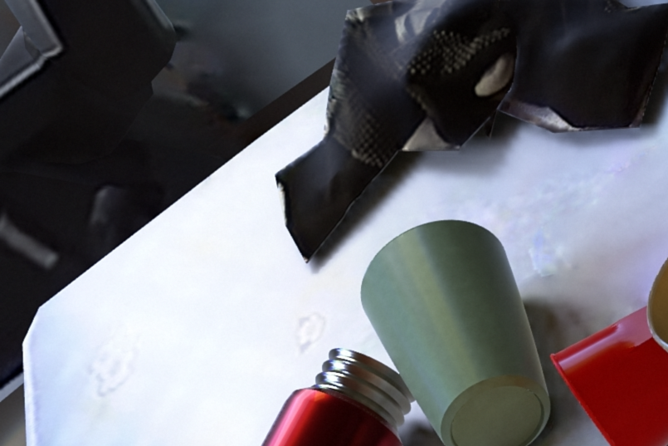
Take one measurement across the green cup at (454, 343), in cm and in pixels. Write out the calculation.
Actual size: about 6.6 cm
Edge pixels: (393, 364), (527, 319)
Size in the image = sqrt((527 - 393)^2 + (364 - 319)^2) = 141 px
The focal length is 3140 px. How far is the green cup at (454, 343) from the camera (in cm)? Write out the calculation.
Depth = focal length * actual size / size in the image = 3140 * 6.6 / 141 = 147.0 cm
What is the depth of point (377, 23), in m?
1.69
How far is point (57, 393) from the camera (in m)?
1.73
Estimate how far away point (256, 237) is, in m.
1.69
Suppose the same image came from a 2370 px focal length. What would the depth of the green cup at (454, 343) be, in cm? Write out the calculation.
Depth = focal length * actual size / size in the image = 2370 * 6.6 / 141 = 110.9 cm
